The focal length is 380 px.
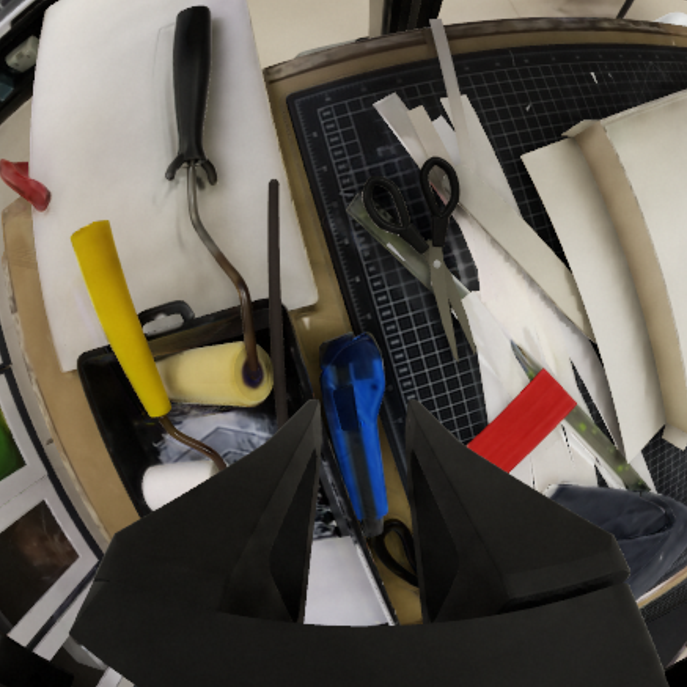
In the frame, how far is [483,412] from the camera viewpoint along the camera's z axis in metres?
0.256

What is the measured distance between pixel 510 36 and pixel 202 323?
29.7 cm

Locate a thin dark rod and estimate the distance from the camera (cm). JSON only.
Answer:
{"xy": [271, 203], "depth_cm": 15.8}

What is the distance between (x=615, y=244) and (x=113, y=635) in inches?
12.48

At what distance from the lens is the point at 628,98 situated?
200mm

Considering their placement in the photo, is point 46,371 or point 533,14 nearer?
point 46,371

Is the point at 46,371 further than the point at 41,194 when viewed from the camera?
Yes

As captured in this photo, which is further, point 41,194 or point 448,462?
point 41,194

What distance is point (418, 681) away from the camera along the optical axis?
0.029m

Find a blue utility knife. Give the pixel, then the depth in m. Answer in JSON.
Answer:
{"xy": [357, 362], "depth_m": 0.240}

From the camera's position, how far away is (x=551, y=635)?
0.030 meters

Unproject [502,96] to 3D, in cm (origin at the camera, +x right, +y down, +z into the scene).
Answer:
(11.0, -17.1, 21.1)

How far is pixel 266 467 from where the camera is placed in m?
0.068

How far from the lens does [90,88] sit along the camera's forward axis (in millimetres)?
218

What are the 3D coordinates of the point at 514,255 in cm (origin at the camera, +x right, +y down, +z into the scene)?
(11.1, -5.6, 22.6)

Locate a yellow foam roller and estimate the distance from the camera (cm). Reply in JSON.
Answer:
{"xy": [213, 378], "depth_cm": 19.1}

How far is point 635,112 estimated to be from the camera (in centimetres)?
17.5

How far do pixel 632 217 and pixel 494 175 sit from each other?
0.342 feet

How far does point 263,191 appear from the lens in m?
0.229

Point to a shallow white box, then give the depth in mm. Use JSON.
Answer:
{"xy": [661, 222], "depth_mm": 217}

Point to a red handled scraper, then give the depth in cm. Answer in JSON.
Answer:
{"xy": [508, 433], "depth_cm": 25.1}

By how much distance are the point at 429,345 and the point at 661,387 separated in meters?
0.214

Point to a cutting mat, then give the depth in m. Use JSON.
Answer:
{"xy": [670, 601], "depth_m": 0.304}
